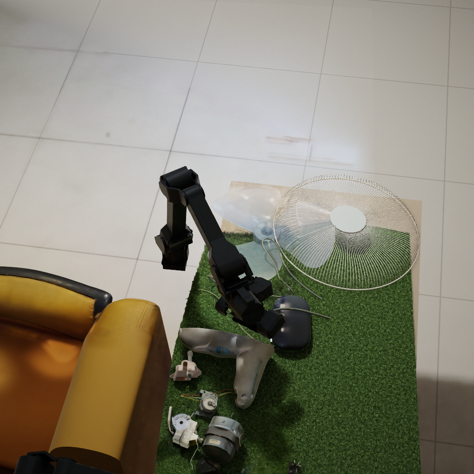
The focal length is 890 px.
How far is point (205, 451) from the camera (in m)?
2.042
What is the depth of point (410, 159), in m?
3.656
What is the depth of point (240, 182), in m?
2.627
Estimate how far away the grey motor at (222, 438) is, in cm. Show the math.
Physical span: about 10.6 cm
Edge pixels: (212, 458), (233, 419)
Span in the image = sqrt((233 - 212)^2 + (458 - 419)^2) = 44 px
Distance from the camera = focal length * physical span / span in the image = 890 * 10.6 / 44 = 214.4 cm
